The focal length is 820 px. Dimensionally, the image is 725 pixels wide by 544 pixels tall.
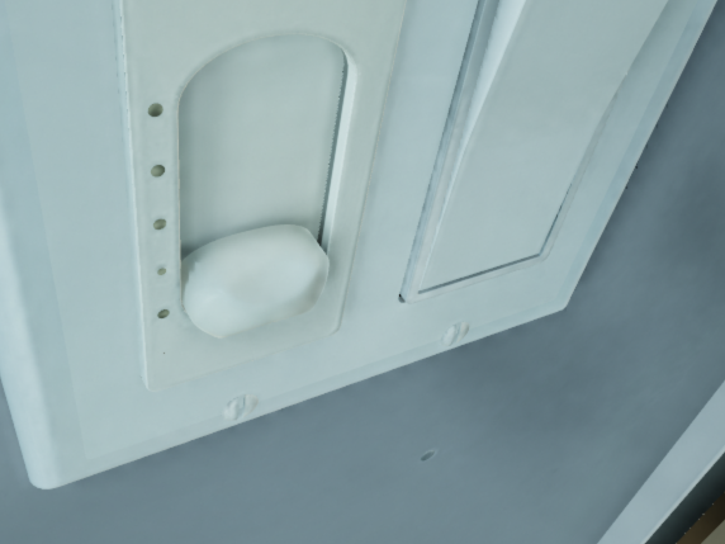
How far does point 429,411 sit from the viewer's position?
7.62 inches

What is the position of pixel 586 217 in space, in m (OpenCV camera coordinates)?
(0.043, -0.010, 0.157)

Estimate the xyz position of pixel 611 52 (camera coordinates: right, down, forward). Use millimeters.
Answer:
(36, -31, 121)

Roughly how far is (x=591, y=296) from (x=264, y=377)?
92 mm

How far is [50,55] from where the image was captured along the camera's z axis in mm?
83

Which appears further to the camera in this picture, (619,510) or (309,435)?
(619,510)

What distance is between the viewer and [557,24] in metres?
0.110

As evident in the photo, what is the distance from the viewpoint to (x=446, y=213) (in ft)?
0.430

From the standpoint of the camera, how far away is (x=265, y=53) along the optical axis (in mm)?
97

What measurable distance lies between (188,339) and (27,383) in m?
0.023

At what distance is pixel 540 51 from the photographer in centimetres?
11.2

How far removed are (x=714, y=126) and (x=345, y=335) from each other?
89mm

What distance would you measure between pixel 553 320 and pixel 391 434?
1.85 inches

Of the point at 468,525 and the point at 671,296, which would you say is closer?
the point at 671,296

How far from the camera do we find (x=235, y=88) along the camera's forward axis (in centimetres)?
9.8

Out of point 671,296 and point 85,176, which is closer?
point 85,176

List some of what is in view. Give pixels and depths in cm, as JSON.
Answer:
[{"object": "light switch", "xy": [526, 156], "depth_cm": 13.1}, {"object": "dimmer slider switch", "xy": [283, 268], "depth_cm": 11.4}]

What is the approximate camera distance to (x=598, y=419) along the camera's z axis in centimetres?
26.2
